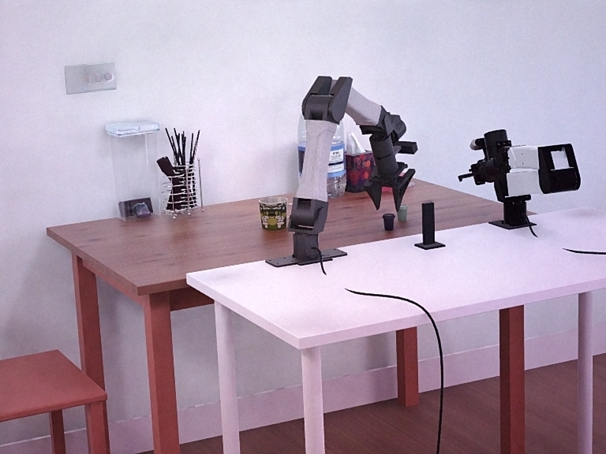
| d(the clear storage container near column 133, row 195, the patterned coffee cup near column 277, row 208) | 0.46 metres |
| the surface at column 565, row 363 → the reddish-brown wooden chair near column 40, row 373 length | 2.02 metres |
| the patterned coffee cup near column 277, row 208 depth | 3.70 metres |
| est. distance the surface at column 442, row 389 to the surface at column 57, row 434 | 1.36 metres |
